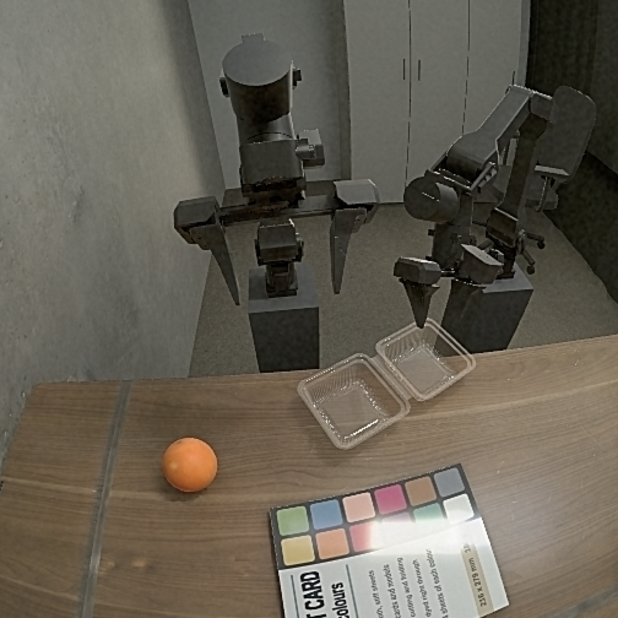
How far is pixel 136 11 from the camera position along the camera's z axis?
115.4cm

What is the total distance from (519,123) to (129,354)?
1152 millimetres

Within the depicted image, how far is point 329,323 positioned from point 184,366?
73.8cm

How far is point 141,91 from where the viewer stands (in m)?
1.255

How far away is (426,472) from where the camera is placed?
505 mm

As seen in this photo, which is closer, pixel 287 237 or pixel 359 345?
pixel 287 237

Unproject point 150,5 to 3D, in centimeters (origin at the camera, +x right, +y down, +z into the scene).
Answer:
(-66.6, -143.5, 130.1)

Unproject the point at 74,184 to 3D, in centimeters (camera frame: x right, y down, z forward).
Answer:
(-57.6, -32.3, 80.6)

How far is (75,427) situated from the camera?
55.5cm

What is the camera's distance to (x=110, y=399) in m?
0.600

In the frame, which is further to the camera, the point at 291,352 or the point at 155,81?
the point at 155,81

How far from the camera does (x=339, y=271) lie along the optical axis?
1.130 feet

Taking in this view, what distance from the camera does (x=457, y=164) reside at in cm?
50.6

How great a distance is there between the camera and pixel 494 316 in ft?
2.735

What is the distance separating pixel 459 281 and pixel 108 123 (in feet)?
3.534

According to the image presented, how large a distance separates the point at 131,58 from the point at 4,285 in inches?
43.28

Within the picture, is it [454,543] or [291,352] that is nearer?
[454,543]
